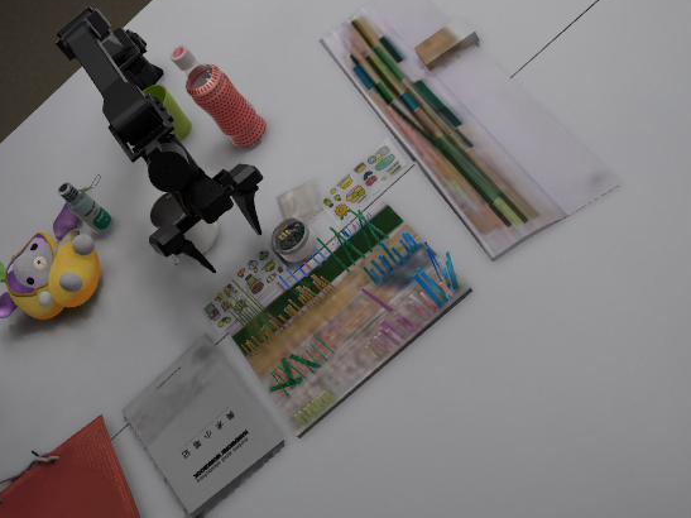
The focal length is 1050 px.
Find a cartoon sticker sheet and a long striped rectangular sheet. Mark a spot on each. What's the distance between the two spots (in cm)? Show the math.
Cartoon sticker sheet: pixel (342, 196), depth ≈ 160.2 cm
Long striped rectangular sheet: pixel (498, 126), depth ≈ 151.7 cm
Difference in the image plane ≈ 23.6 cm
Depth difference = 160.2 - 151.7 = 8.5 cm
Straight-line distance = √(difference in the image plane² + depth difference²) = √(23.6² + 8.5²) = 25.1 cm
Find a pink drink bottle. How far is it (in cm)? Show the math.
Location: (216, 85)
Edges: (210, 116), (238, 91)
Apparent size = √((238 - 210)² + (116 - 91)²) = 38 px
Real size ≈ 6.1 cm
Distance = focal length × real size / apparent size = 1050 × 6.1 / 38 = 168.6 cm
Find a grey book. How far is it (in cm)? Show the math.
Location: (196, 426)
Edges: (154, 459), (248, 389)
Apparent size = √((248 - 154)² + (459 - 389)²) = 117 px
Real size ≈ 17.1 cm
Distance = focal length × real size / apparent size = 1050 × 17.1 / 117 = 153.5 cm
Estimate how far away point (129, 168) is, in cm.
190.8
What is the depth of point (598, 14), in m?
1.53
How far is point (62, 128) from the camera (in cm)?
208.3
